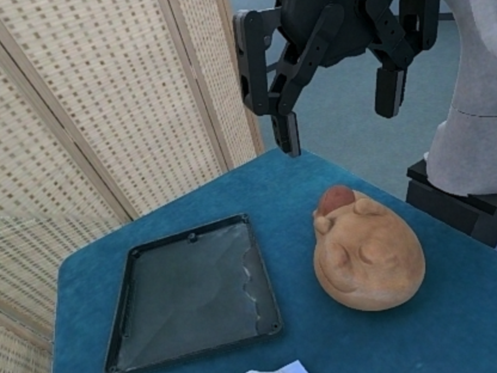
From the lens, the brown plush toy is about 332 millimeters away.
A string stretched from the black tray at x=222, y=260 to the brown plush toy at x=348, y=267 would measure 273 millimeters.
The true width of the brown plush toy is 162 millimeters.
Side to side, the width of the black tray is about 288 millimeters.
